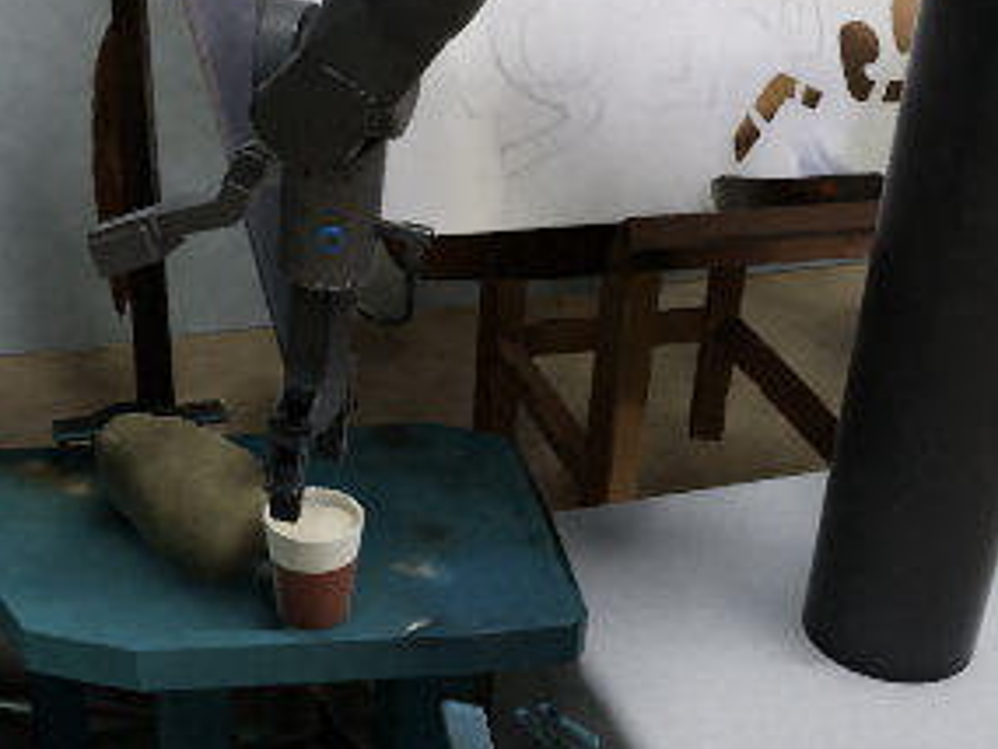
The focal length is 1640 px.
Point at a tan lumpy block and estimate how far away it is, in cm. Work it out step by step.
Position in the image: (197, 509)
Endpoints: (142, 531), (230, 443)
Apparent size = √((230 - 142)² + (531 - 443)²) = 124 px
Actual size ≈ 8.3 cm
Distance = focal length × actual size / apparent size = 1640 × 8.3 / 124 = 109.8 cm
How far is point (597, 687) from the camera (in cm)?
115.3
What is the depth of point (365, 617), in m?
1.06
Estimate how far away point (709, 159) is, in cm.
135.1
